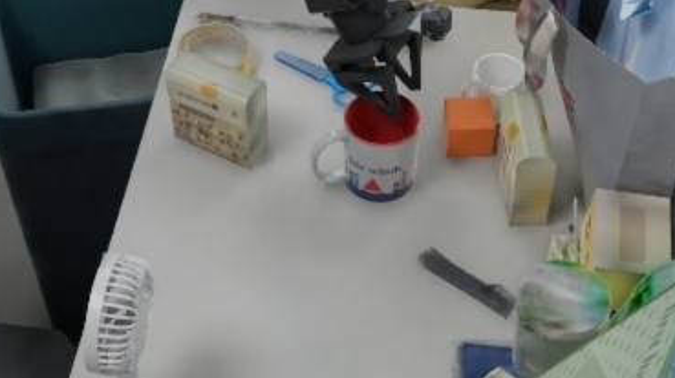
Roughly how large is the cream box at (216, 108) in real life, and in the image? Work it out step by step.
Actual size ≈ 12.1 cm
Endpoints: (166, 89), (268, 129)
Size in the image = √((268 - 166)² + (129 - 89)²) = 110 px
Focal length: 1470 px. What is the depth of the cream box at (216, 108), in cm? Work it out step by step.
Distance from the camera = focal length × actual size / size in the image = 1470 × 12.1 / 110 = 161.7 cm
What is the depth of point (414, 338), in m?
1.497
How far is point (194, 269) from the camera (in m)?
1.545
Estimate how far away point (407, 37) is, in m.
1.552
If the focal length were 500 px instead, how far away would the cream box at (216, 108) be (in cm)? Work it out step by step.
Distance from the camera = focal length × actual size / size in the image = 500 × 12.1 / 110 = 55.0 cm
